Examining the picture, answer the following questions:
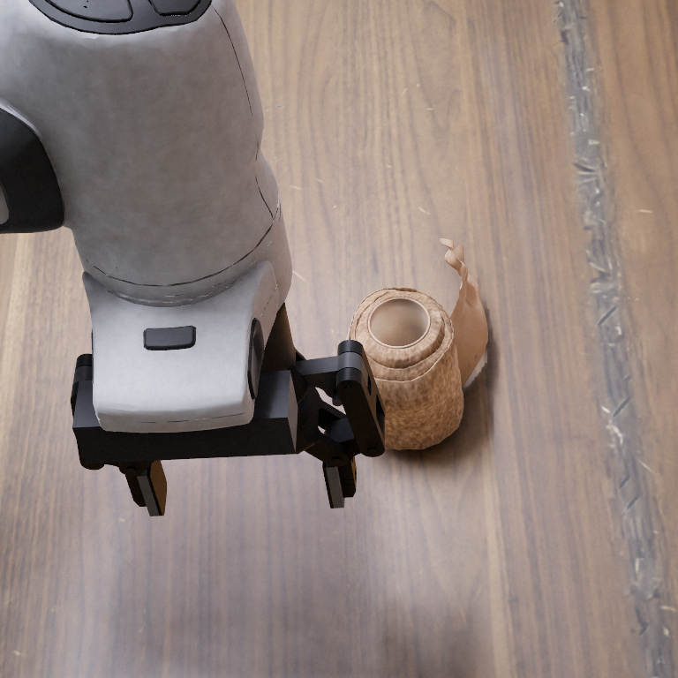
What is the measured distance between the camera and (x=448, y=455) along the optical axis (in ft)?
3.338

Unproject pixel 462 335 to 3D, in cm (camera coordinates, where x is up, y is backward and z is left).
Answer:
(0.2, -101.4, -6.8)

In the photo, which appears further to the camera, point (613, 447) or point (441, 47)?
point (441, 47)

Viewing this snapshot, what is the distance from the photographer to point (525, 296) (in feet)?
3.527

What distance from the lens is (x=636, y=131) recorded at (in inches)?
44.87

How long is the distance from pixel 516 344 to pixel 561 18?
262 millimetres

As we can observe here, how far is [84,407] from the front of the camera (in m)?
0.762

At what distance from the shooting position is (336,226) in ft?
3.673

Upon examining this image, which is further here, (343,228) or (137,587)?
(343,228)

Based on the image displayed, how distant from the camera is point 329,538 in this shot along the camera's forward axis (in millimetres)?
995

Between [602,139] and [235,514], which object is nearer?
[235,514]

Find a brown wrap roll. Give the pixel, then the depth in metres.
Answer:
[423,400], 0.974 metres

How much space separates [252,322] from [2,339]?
38.8cm

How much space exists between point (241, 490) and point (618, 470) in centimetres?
20.9

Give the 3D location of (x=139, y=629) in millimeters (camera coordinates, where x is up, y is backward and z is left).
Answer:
(-155, -974, 107)

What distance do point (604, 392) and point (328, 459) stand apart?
0.220 metres

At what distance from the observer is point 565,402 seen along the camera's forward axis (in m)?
1.030

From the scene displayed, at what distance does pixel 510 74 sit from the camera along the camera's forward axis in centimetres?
117.7
